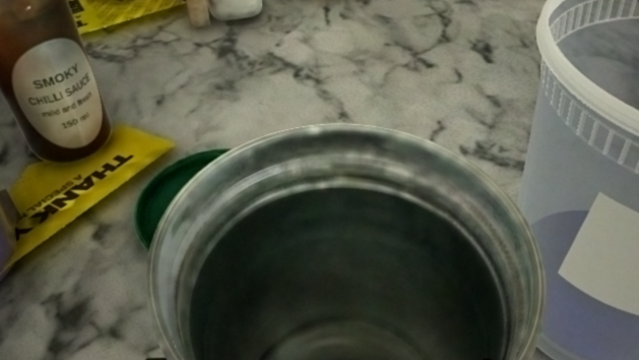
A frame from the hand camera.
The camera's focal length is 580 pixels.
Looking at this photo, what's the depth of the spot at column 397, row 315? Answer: 22.1 centimeters
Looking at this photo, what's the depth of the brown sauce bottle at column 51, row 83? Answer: 31.3 centimeters
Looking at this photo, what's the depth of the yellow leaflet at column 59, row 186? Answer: 33.4 centimeters
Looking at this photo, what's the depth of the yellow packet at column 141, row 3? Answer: 48.3 centimeters
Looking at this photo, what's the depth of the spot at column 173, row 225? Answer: 15.2 centimeters
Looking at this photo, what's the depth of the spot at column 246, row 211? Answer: 18.0 centimeters
